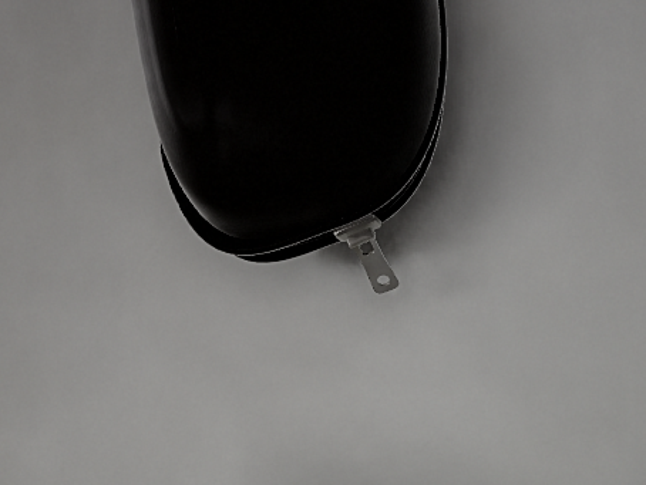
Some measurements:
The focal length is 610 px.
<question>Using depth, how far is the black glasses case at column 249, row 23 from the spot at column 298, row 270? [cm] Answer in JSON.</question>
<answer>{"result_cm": 7.0}</answer>
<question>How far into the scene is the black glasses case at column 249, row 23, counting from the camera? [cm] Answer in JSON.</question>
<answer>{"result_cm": 11.6}</answer>
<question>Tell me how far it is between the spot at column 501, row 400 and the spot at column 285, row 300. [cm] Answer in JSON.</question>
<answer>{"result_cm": 6.0}</answer>
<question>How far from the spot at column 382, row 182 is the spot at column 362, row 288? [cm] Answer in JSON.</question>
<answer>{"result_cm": 4.4}</answer>
